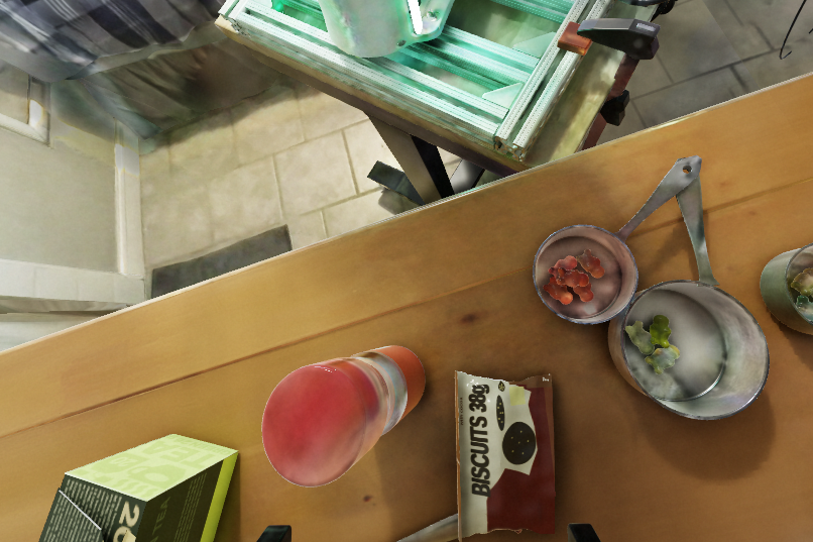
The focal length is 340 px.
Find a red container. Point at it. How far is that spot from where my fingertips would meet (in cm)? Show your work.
Where the fingertips would meet: pixel (431, 524), depth ≈ 11.9 cm
Red container: pixel (402, 368), depth ≈ 23.3 cm
Ahead = object depth − fingertip depth = 23.3 − 11.9 = 11.4 cm
Right of the fingertips ≈ -2.4 cm
Down from the fingertips ≈ -1.1 cm
Distance = √(ahead² + right² + down²) = √(11.4² + (-2.4)² + (-1.1)²) = 11.7 cm
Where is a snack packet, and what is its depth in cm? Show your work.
Position in the image: (524, 495)
Opposite edges: (457, 459), (554, 457)
Size in pixels = √((554 − 457)² + (459 − 457)²) = 97 px
Actual size ≈ 6.7 cm
Distance = focal length × actual size ÷ size in pixels = 340 × 6.7 ÷ 97 = 23.5 cm
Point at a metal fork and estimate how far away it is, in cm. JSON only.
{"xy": [445, 531], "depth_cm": 24.8}
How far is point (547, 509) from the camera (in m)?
0.225
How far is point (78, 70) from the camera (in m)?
1.098
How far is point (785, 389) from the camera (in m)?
0.239
